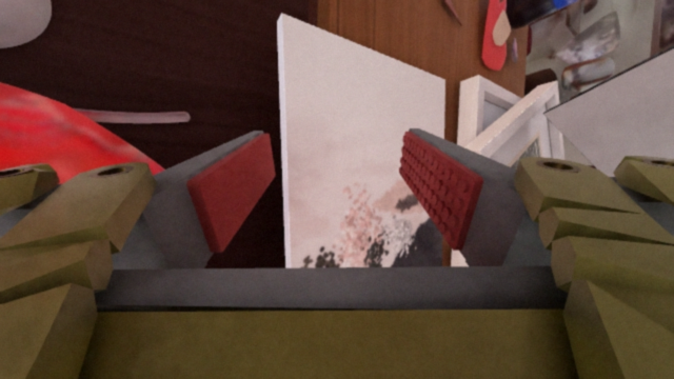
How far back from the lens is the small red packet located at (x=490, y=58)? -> Approximately 322 mm.
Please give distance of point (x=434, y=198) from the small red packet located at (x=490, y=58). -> About 382 mm apart.
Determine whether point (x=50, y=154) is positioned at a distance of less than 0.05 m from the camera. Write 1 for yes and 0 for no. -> 0
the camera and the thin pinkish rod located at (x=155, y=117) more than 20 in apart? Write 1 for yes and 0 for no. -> 0
